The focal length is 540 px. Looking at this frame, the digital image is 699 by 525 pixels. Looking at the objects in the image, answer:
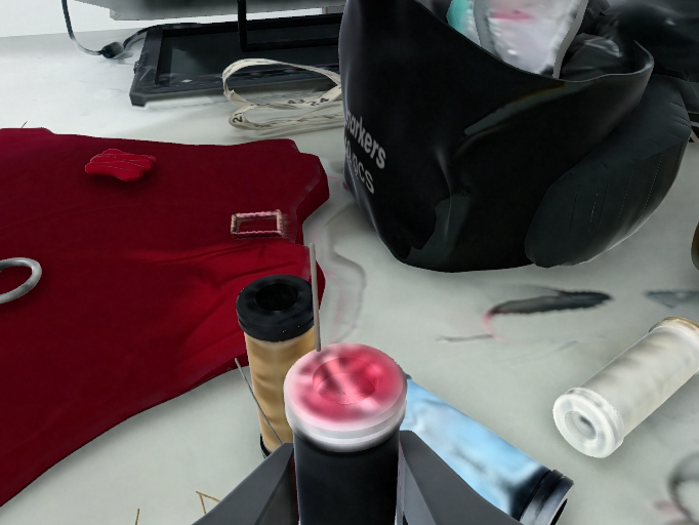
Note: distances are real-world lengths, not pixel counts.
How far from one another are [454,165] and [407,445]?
118 millimetres

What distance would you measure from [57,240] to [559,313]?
21.3 centimetres

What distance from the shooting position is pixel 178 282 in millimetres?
209

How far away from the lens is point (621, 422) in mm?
145

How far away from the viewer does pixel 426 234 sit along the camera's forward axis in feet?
0.730

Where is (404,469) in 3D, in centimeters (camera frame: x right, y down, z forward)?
(0.8, 3.2, 8.3)

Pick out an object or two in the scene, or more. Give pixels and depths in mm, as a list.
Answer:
- small black thread spool (347,495): 85 mm
- small white thread spool (667,367): 159 mm
- black bag (603,212): 195 mm
- cream measuring tape (241,123): 353 mm
- black pouch (452,125): 176 mm

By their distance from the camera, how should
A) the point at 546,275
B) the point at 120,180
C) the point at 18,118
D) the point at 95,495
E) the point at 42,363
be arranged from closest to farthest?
1. the point at 95,495
2. the point at 42,363
3. the point at 546,275
4. the point at 120,180
5. the point at 18,118

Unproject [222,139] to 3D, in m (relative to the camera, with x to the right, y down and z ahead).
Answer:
(-0.084, -0.081, 0.358)

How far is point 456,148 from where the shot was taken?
0.571ft

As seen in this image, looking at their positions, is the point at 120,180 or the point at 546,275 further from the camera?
the point at 120,180

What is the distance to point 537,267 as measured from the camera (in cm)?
23.2

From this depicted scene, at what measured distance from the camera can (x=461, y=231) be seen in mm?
202

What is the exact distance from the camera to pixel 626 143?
0.607ft

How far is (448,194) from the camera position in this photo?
0.198 meters

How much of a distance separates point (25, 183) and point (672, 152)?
29.0 cm

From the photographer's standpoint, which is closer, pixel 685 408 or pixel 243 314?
pixel 243 314

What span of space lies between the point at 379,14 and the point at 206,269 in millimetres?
121
